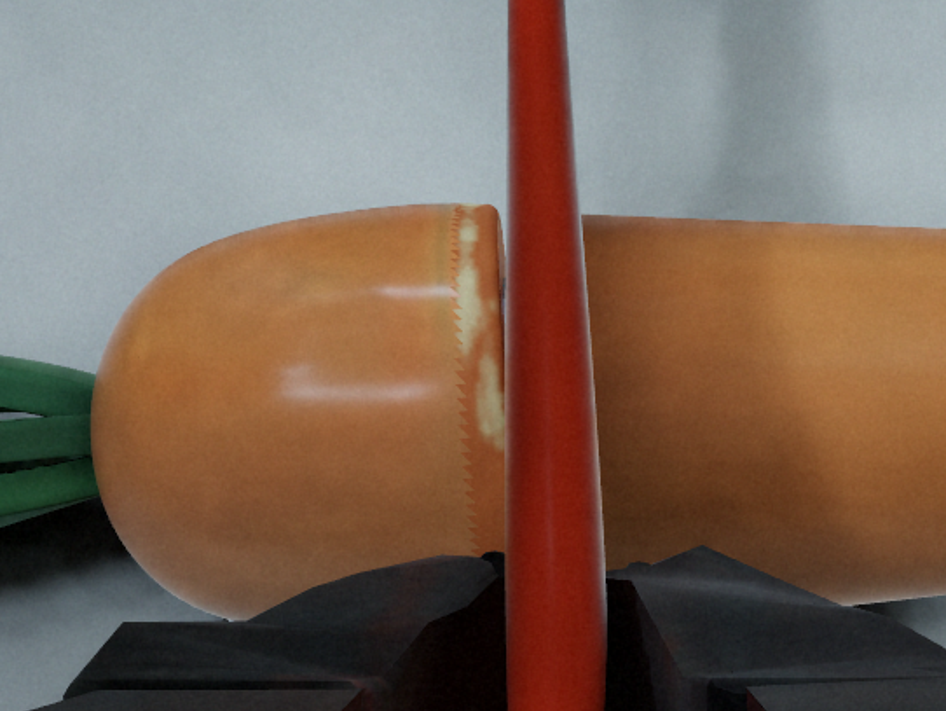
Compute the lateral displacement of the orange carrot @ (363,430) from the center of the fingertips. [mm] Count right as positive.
-15

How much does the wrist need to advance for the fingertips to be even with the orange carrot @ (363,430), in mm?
37

